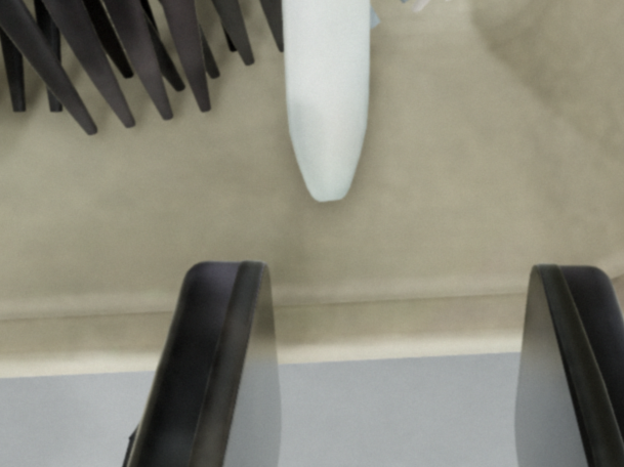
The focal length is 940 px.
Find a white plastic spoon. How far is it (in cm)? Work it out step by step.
Pixel: (340, 107)
Edge pixels: (285, 98), (368, 98)
Size in the image = 368 - 285 = 83 px
True size: about 1.1 cm
Depth = focal length * true size / size in the image = 940 * 1.1 / 83 = 12.5 cm
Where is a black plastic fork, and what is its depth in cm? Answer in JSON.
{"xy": [26, 34], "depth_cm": 12.0}
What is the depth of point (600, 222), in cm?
13.3
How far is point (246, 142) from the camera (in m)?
0.143
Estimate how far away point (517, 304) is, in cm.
13.2
